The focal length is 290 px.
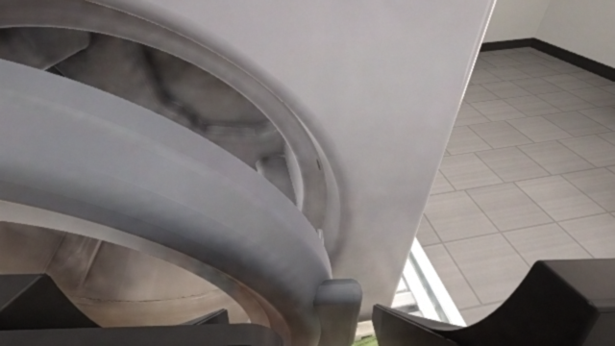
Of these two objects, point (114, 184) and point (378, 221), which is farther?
point (378, 221)

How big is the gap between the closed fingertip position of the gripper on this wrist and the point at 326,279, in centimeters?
4.8

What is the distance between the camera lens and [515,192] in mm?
1613

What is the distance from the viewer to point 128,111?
0.072 m

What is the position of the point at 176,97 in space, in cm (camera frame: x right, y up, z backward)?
(-10.2, 5.9, -22.4)

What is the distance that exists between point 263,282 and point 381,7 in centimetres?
9.9

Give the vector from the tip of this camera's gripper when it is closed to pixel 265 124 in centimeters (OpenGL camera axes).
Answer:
(-3.3, 11.5, -10.2)

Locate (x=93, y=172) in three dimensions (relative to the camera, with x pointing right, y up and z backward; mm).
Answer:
(-46, 0, -63)

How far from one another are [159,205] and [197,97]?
18.0 cm

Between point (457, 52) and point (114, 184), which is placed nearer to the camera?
point (114, 184)

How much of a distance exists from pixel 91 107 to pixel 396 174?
129 mm

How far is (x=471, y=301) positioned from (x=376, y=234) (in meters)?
1.261

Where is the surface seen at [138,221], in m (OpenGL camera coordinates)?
(-0.040, -0.012, -0.069)

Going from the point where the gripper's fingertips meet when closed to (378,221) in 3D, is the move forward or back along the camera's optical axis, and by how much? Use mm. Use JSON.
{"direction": "forward", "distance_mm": 25}

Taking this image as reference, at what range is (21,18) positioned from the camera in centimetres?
10.4

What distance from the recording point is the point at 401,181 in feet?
0.509

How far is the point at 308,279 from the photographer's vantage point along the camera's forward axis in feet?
0.336

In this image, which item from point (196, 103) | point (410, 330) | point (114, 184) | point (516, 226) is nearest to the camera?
point (114, 184)

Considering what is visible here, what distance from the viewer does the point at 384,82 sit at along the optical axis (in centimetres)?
11.6

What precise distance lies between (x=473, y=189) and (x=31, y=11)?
1.866 m

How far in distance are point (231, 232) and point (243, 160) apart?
0.184 meters

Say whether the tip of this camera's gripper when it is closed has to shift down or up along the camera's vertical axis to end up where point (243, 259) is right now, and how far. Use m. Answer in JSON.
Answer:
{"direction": "up", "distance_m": 0.048}

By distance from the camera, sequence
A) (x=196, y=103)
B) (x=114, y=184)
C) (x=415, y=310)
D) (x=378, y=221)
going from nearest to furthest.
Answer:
(x=114, y=184) < (x=378, y=221) < (x=196, y=103) < (x=415, y=310)

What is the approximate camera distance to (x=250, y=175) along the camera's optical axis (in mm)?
88

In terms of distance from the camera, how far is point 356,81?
0.113 meters

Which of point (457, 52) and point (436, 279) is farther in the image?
point (436, 279)

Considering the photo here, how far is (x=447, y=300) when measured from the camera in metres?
0.305
